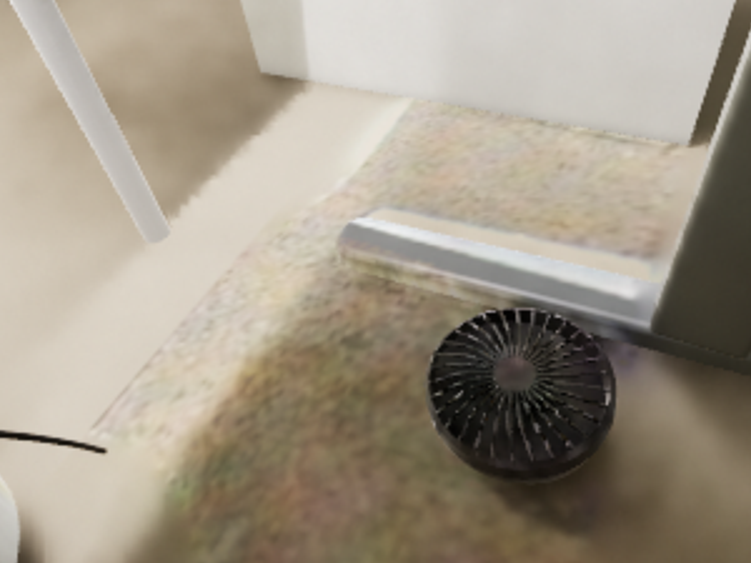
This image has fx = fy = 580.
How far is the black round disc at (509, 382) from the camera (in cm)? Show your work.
Physical span ≈ 15.6 cm
Edge pixels: (454, 327), (586, 460)
Span in the image = √((586 - 454)² + (460 - 327)²) = 187 px
Distance from the camera = focal length × physical span / span in the image = 580 × 15.6 / 187 = 48.4 cm
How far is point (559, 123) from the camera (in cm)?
83.2
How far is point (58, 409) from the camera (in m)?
0.606
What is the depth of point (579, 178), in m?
0.745
